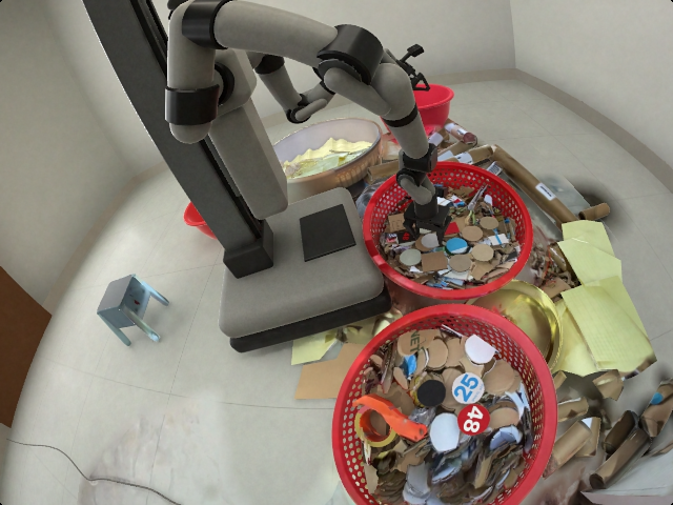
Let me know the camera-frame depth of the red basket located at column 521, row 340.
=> Its depth is about 15.1 in.
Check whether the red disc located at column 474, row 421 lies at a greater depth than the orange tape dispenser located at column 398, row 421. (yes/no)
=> No.
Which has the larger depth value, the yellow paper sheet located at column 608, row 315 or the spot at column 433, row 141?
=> The spot at column 433, row 141 is farther.
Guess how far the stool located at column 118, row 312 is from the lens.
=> I'd estimate 34.4 in.
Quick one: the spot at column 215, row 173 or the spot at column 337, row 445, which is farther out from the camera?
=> The spot at column 215, row 173, I'd say.
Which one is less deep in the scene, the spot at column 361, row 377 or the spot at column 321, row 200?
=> The spot at column 361, row 377 sits closer.
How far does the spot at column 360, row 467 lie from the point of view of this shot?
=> Approximately 19.2 in.
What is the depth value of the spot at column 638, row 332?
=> Depth: 15.8 in.
